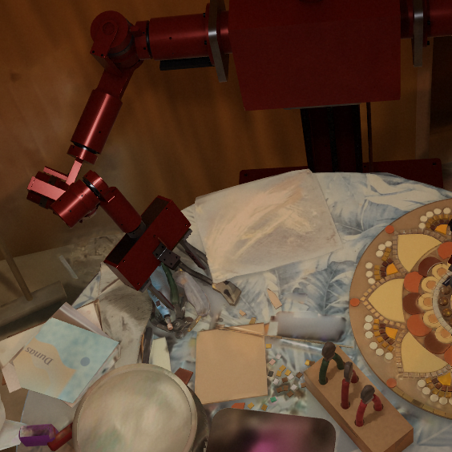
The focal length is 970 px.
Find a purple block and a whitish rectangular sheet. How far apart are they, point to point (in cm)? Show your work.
Purple block: pixel (31, 435), depth ≈ 186.9 cm
Whitish rectangular sheet: pixel (244, 239), depth ≈ 205.6 cm
Offset in the image plane ≈ 56.8 cm
Depth offset = 205.6 − 186.9 = 18.7 cm
Distance = √(offset in the image plane² + depth offset²) = √(56.8² + 18.7²) = 59.8 cm
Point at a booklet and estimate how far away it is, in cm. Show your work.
Pixel: (69, 369)
Opposite edges: (35, 391), (83, 328)
Apparent span = √((83 − 35)² + (391 − 328)²) = 79 px
Actual span ≈ 15.8 cm
Depth = focal length × actual span ÷ apparent span = 970 × 15.8 ÷ 79 = 194.0 cm
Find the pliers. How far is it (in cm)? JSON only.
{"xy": [350, 375], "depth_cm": 168.2}
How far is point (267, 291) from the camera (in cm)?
198.0
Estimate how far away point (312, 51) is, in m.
1.76
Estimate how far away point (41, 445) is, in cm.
189.3
